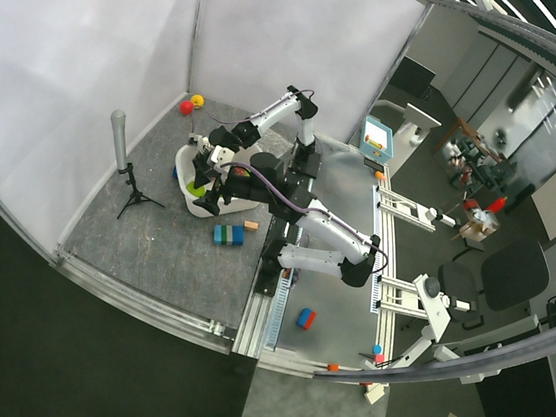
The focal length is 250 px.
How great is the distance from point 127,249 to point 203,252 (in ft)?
0.902

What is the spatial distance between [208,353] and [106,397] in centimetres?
71.5

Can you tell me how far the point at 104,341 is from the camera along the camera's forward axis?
1087mm

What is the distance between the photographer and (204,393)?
111.2 centimetres

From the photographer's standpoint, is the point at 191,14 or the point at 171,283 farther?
the point at 191,14

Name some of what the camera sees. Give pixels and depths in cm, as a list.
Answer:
- black tripod [131,176]: 73.4 cm
- grey microphone [119,125]: 59.8 cm

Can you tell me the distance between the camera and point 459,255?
1588 millimetres

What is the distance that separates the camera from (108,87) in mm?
698

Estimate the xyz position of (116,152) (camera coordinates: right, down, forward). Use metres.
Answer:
(-0.478, -0.166, 0.621)

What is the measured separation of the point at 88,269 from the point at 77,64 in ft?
2.201

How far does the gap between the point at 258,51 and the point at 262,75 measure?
14.5 cm

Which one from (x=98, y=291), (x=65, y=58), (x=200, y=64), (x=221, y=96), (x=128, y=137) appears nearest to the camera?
(x=65, y=58)

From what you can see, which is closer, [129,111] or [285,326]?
[285,326]

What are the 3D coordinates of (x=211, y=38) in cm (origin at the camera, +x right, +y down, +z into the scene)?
(-35.8, -91.2, 110.0)

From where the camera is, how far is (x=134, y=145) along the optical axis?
1.012 m

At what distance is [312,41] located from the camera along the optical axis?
102.7 cm

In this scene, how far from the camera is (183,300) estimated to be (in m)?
0.723

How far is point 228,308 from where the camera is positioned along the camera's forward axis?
2.469 ft
